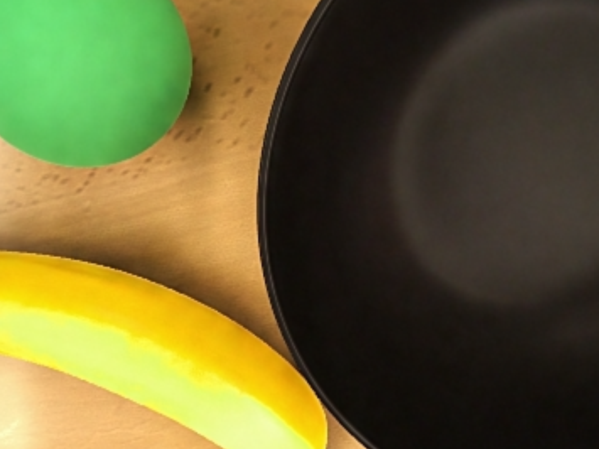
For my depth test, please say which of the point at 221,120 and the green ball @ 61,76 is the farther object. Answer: the point at 221,120
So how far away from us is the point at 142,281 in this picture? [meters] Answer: 0.189 m
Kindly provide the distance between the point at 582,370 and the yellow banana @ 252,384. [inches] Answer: 4.3 in
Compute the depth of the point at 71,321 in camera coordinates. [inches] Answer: 6.9 in
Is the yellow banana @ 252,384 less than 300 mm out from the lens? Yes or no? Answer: yes
